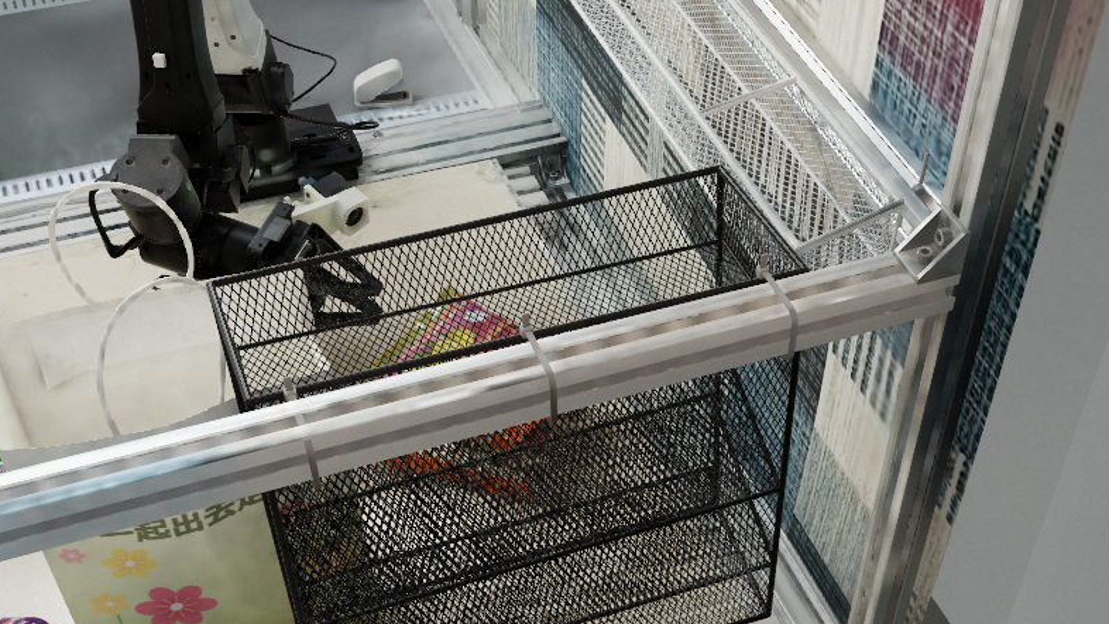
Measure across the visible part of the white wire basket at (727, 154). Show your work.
Actual size ≈ 9.2 cm
Edges: (678, 153), (787, 60)
Size in the image = √((787 − 678)² + (153 − 60)²) = 143 px
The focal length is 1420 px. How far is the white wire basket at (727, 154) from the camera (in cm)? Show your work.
Depth = focal length × actual size / size in the image = 1420 × 9.2 / 143 = 91.4 cm
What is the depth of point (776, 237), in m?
0.83
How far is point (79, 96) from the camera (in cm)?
158.4
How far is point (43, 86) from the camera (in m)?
1.59
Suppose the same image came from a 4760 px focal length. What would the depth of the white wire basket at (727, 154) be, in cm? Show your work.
Depth = focal length × actual size / size in the image = 4760 × 9.2 / 143 = 306.2 cm
